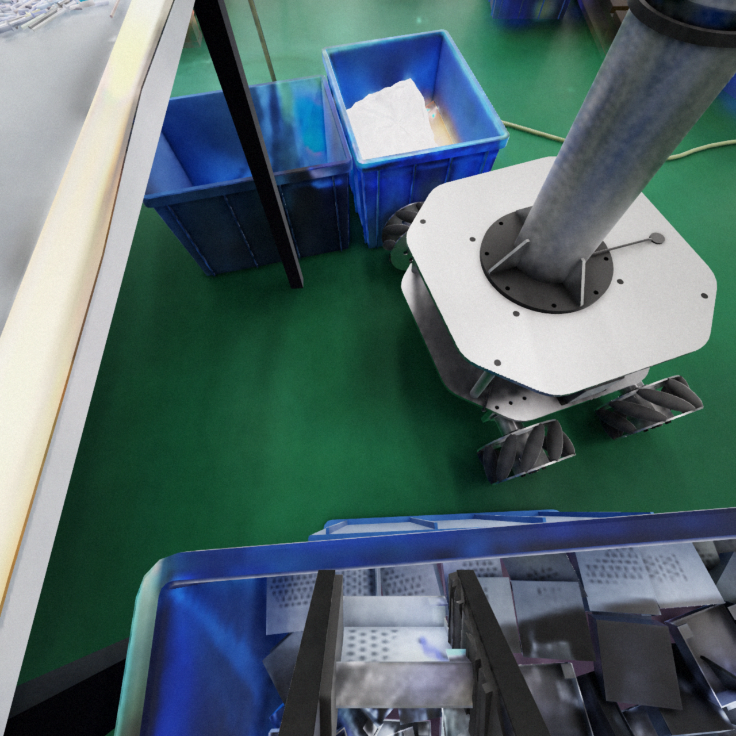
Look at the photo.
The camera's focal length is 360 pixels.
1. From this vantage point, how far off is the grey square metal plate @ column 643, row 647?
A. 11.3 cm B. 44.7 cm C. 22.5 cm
C
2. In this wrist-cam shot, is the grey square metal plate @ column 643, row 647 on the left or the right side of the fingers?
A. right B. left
A
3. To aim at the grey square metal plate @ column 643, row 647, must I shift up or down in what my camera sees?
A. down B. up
A
